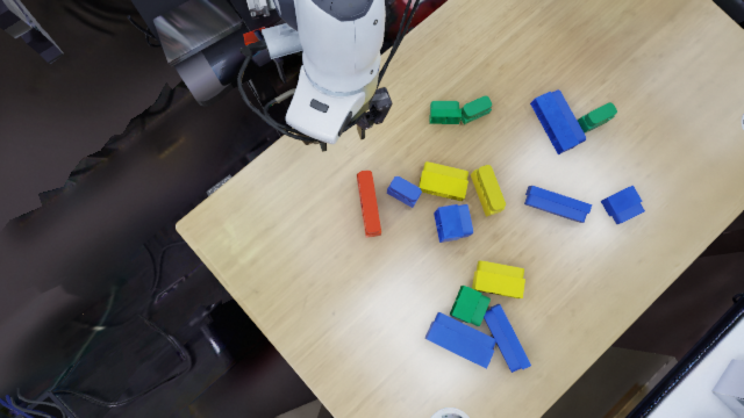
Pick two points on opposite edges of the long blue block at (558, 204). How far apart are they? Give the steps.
Actual size ~ 12.7 cm
Edges: (525, 193), (586, 214)
Size in pixels = sqrt((586 - 525)**2 + (214 - 193)**2) = 65 px
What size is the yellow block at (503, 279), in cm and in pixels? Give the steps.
Actual size ~ 9.8 cm
Edges: (474, 274), (524, 284)
Size in pixels = sqrt((524 - 474)**2 + (284 - 274)**2) = 51 px
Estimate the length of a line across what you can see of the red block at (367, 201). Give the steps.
Actual size ~ 13.1 cm
Edges: (363, 170), (373, 236)
Size in pixels = sqrt((373 - 363)**2 + (236 - 170)**2) = 67 px
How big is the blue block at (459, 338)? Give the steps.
Actual size ~ 13.0 cm
Edges: (430, 324), (492, 355)
Size in pixels = sqrt((492 - 430)**2 + (355 - 324)**2) = 69 px
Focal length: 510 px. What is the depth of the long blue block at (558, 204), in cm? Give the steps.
Distance = focal length * actual size / size in pixels = 510 * 12.7 / 65 = 99.6 cm
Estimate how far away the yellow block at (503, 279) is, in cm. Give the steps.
Distance = focal length * actual size / size in pixels = 510 * 9.8 / 51 = 98.0 cm
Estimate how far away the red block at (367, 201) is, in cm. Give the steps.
Distance = focal length * actual size / size in pixels = 510 * 13.1 / 67 = 99.7 cm
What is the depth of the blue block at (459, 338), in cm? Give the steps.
Distance = focal length * actual size / size in pixels = 510 * 13.0 / 69 = 96.1 cm
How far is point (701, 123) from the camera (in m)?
1.109
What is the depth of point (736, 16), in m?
1.273
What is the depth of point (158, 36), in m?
1.090
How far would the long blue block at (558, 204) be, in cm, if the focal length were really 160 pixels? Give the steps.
Distance = focal length * actual size / size in pixels = 160 * 12.7 / 65 = 31.3 cm
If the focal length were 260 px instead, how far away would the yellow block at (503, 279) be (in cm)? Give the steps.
Distance = focal length * actual size / size in pixels = 260 * 9.8 / 51 = 50.0 cm
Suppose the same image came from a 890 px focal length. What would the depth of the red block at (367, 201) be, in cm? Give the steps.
Distance = focal length * actual size / size in pixels = 890 * 13.1 / 67 = 174.0 cm
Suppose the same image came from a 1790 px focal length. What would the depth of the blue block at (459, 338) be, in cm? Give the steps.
Distance = focal length * actual size / size in pixels = 1790 * 13.0 / 69 = 337.2 cm
